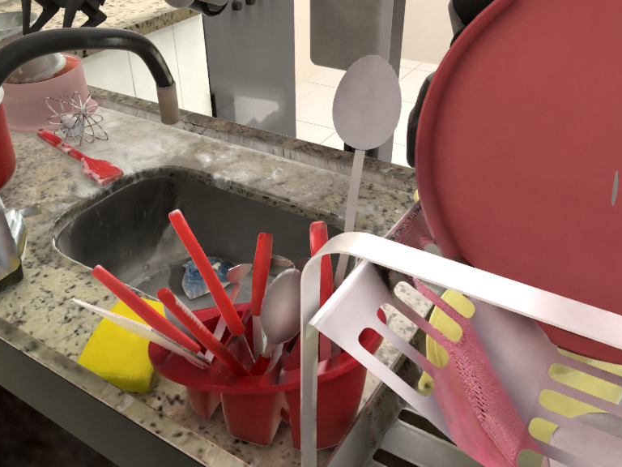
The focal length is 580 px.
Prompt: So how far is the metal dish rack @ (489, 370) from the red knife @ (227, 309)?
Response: 23.5cm

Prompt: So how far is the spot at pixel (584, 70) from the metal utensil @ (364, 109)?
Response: 15.6cm

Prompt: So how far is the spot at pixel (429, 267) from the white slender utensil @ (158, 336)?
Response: 24.9cm

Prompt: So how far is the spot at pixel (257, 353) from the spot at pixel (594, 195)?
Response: 32.1cm

